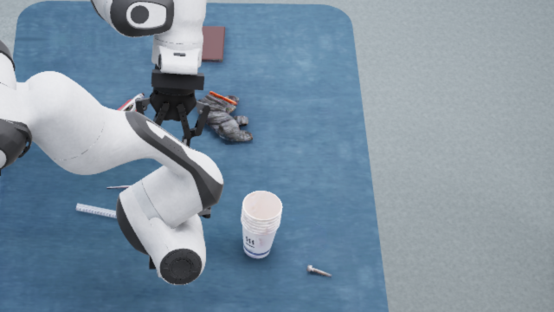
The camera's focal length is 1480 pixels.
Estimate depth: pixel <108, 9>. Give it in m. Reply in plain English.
Its depth is about 2.54 metres.

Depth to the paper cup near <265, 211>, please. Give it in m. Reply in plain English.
2.82 metres, roughly.

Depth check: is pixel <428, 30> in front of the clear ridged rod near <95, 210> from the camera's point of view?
no

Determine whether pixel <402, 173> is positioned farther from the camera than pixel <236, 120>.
yes

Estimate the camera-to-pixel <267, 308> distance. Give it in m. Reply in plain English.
Around 2.75 metres.

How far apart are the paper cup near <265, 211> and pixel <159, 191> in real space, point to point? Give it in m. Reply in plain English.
I'd say 0.47 metres.

